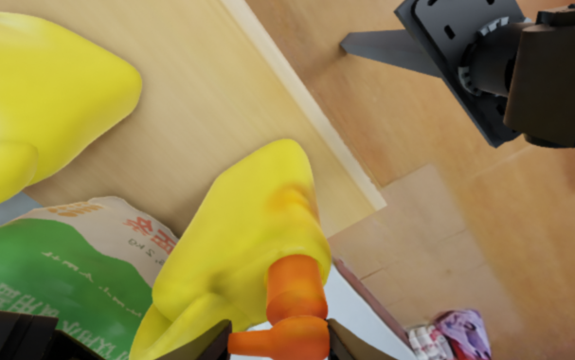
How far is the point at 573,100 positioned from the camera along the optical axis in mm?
156

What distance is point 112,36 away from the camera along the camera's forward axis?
26.9 cm

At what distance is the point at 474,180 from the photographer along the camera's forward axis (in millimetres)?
1159

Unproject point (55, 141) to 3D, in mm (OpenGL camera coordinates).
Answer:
(-150, 25, -166)

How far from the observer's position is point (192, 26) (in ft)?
0.870

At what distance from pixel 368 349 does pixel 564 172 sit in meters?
1.567

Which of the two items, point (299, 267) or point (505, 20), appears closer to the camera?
point (299, 267)

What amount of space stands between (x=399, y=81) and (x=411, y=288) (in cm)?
114.3

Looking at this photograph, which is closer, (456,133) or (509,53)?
(509,53)

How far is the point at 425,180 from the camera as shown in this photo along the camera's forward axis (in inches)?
45.59

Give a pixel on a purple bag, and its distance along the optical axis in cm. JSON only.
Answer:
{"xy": [455, 326], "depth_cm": 156.3}

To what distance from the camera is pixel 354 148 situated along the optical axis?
108.3cm

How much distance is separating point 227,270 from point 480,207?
4.639 ft

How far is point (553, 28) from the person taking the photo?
163 millimetres

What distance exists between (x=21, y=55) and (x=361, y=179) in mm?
348

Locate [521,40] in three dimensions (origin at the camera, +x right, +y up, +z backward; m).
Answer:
(0.161, 0.096, -0.181)

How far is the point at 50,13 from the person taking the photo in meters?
0.259

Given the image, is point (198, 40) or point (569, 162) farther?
point (569, 162)
